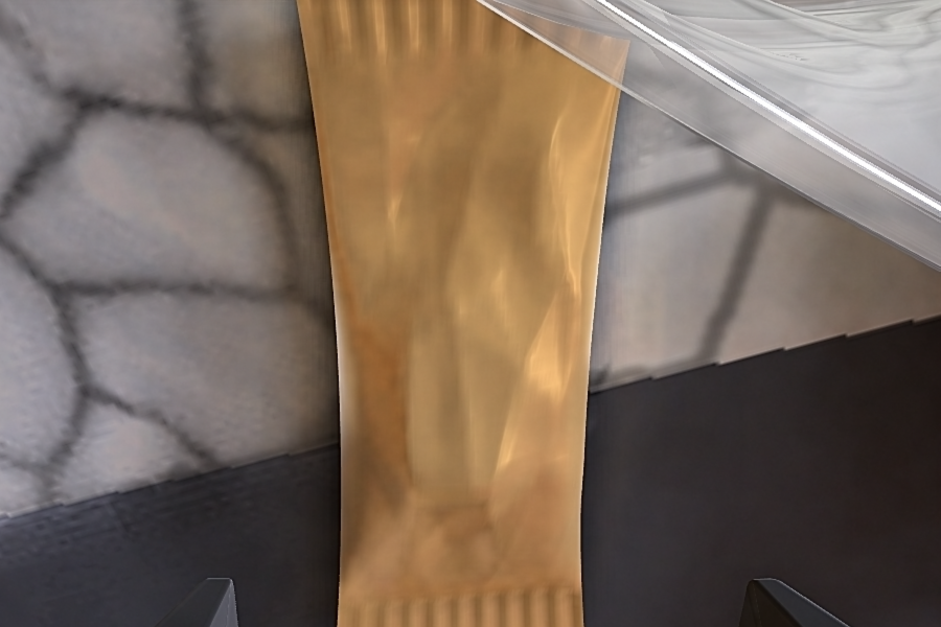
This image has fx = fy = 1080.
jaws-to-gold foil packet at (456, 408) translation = 0.3 cm left, then 1.8 cm up, then 1.5 cm forward
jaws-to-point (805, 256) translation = 3.8 cm right, then 3.0 cm up, then 3.0 cm forward
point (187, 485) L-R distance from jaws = 3.8 cm left
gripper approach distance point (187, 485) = 3.0 cm
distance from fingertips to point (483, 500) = 1.5 cm
